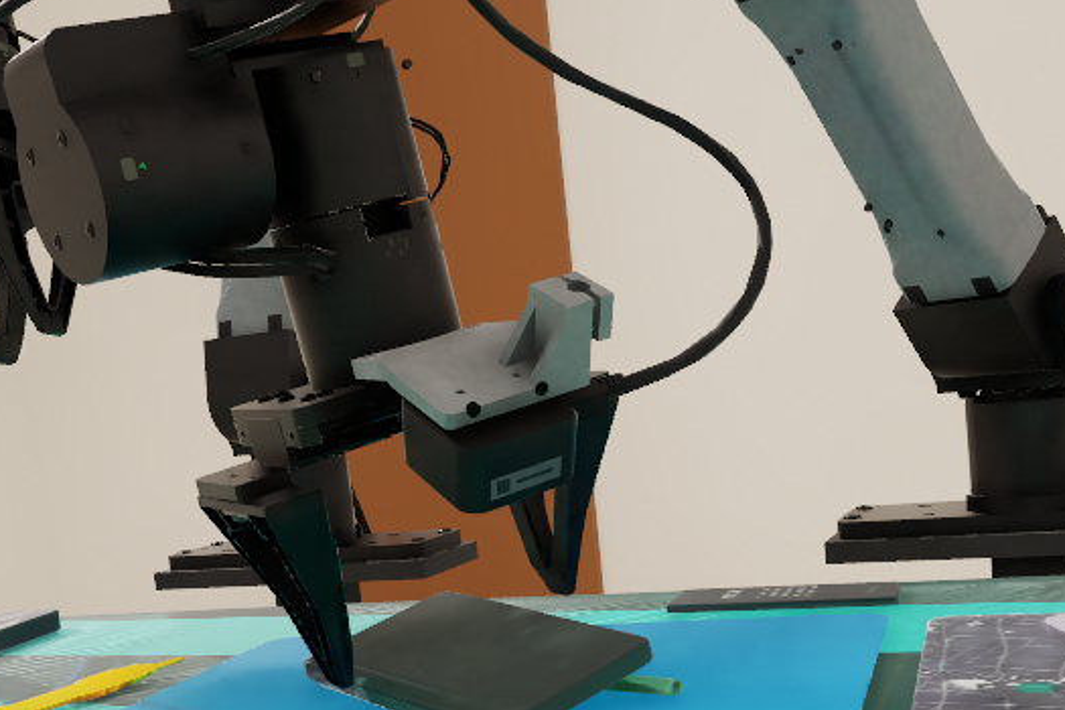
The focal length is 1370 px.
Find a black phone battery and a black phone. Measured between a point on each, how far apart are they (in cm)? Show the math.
Black phone battery: pixel (719, 595), depth ≈ 65.7 cm
Black phone: pixel (493, 662), depth ≈ 48.8 cm
Gap across the image ≈ 10.9 cm
Depth gap = 65.7 - 48.8 = 16.9 cm
Total distance = √(gap across the image² + depth gap²) = √(10.9² + 16.9²) = 20.1 cm
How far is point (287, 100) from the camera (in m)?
0.44
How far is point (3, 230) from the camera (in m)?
0.61
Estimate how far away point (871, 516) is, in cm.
76.5
